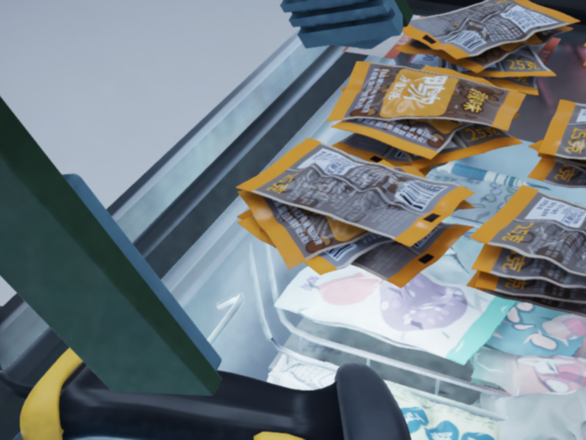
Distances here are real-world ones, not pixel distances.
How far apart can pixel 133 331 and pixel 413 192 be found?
22.11 inches

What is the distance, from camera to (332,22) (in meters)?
0.289

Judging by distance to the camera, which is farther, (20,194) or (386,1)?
(386,1)

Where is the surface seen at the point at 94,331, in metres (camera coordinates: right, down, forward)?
(-0.033, 0.018, 0.228)

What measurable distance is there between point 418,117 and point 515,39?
0.488ft

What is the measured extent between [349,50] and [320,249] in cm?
31.1

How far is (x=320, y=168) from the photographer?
31.23 inches

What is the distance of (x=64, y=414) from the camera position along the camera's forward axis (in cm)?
61.0

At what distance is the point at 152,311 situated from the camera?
8.64 inches

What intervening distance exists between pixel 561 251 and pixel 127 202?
0.873 ft

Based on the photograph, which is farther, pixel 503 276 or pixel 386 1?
pixel 503 276

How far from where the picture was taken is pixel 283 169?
80.6 cm

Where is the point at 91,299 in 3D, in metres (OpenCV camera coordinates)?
(-0.032, 0.013, 0.220)

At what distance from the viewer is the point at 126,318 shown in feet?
0.723

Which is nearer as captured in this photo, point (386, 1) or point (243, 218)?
point (386, 1)

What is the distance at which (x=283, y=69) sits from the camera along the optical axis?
39.68 inches

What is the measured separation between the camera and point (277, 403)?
1.971 ft
